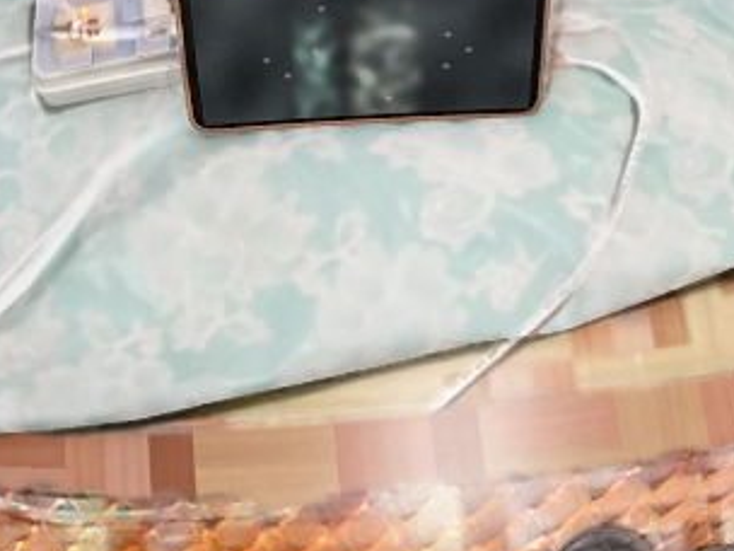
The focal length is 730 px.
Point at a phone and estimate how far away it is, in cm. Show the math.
Pixel: (278, 37)
Opposite edges: (178, 51), (547, 31)
Size in pixels = sqrt((547 - 178)^2 + (51 - 31)^2) = 370 px
Real size ≈ 16.1 cm
Depth = focal length * real size / size in pixels = 730 * 16.1 / 370 = 31.8 cm
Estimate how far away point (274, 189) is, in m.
0.307
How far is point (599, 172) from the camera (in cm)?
32.0
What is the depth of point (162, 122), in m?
0.317
